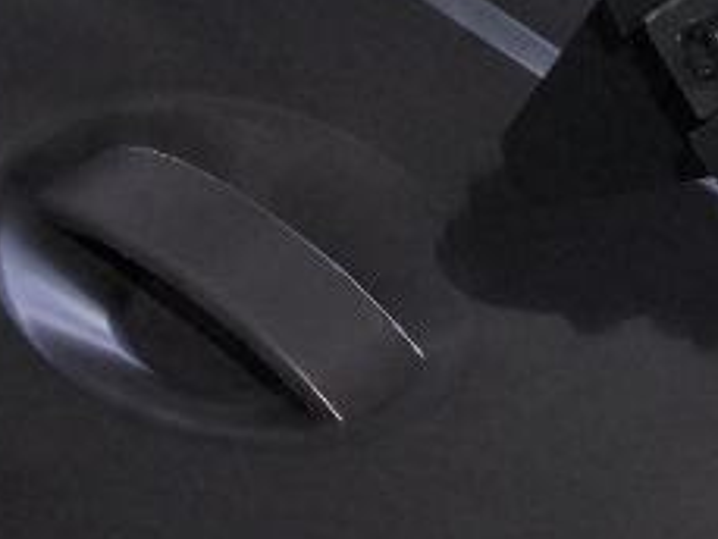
(1) At what distance from the camera does pixel [421, 318] appear?
A) 309 mm
B) 441 mm
Solution: B
(2) Say the depth of pixel [83, 249].
A) 1709 mm
B) 442 mm
C) 869 mm
D) 225 mm
Solution: B
(3) What depth does the camera see pixel [688, 308] at?
A) 950 mm
B) 4291 mm
C) 2019 mm
D) 447 mm
Solution: D
(4) Report the point-to-point distance between pixel [688, 308] and pixel [421, 318].
A) 18 mm
B) 28 mm
Solution: B
(5) What's the distance to pixel [694, 230] from the camera position?
A) 457 mm
B) 279 mm
Solution: A
